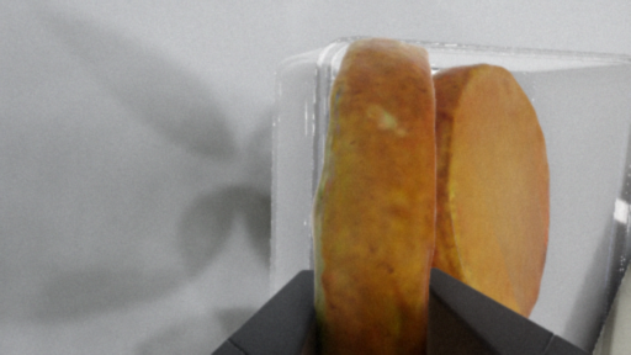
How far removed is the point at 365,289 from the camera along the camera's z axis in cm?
8.2

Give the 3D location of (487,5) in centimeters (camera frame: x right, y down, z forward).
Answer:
(7.2, -7.2, 23.7)

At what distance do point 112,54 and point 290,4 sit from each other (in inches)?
2.51

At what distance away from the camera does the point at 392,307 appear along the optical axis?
8.1cm

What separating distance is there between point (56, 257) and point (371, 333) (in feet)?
0.453

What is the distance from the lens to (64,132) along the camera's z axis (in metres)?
0.179

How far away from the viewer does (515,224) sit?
20.9 centimetres

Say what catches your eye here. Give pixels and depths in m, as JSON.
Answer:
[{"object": "plain hamburger bun", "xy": [369, 115], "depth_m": 0.091}]

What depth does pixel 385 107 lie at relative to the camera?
0.091m

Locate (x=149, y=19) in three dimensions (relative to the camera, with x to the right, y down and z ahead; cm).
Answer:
(-5.4, -5.1, 18.3)

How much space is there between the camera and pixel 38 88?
0.173 m

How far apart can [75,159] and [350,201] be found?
0.416 ft

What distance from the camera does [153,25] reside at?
0.603ft

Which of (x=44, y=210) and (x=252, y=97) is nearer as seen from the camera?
(x=44, y=210)

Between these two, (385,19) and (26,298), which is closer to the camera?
(26,298)

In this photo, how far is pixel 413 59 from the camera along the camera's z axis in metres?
0.104

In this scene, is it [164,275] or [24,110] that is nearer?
[24,110]

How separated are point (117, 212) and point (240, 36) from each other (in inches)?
2.90
